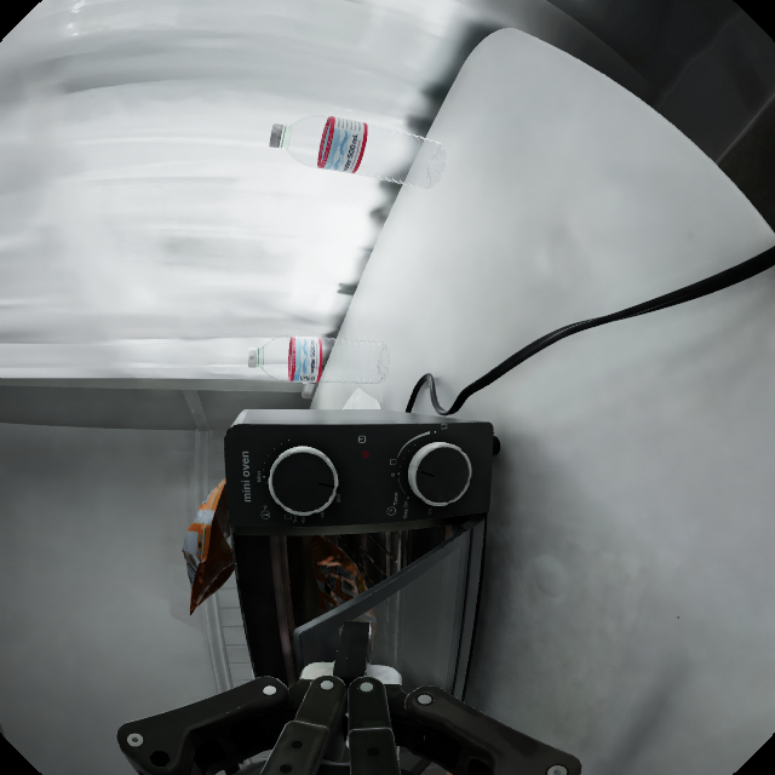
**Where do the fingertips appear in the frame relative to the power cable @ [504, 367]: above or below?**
below

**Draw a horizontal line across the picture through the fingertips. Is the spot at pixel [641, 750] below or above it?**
below

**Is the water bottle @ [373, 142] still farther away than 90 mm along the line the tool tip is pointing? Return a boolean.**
true

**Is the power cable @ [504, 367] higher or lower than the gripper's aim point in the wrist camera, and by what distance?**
up 123 mm

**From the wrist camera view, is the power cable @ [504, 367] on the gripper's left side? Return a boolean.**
false

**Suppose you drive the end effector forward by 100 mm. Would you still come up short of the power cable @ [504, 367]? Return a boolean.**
false

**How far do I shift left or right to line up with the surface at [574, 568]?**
right 135 mm

